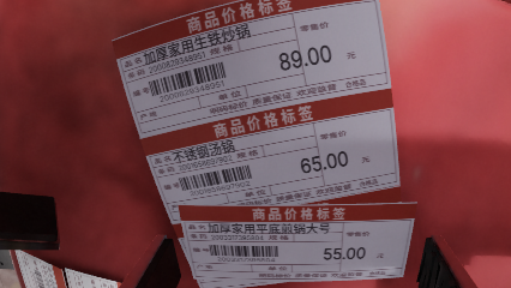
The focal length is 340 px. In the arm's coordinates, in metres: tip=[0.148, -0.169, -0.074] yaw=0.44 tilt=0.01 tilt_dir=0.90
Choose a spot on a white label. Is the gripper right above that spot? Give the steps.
White label: pixel (265, 245)
Going straight down, the gripper lands at: (298, 245)
Error right in the picture ≈ -0.013 m
Error up in the picture ≈ 0.001 m
Picture right, in the arm's axes = (cos(yaw), sin(yaw)) = (cos(0.44), sin(0.44)) = (0.905, 0.426)
Picture up, in the arm's axes = (-sin(yaw), cos(yaw)) = (-0.426, 0.905)
Move = error right × picture right + error up × picture up = -0.013 × (0.905, 0.426) + 0.001 × (-0.426, 0.905) = (-0.012, -0.005) m
New position = tip + move = (0.148, -0.169) + (-0.012, -0.005) = (0.136, -0.174) m
Length of the move = √((-0.012)² + (-0.005)²) = 0.013 m
Lined up (within 0.02 m)? 0.013 < 0.02, so yes
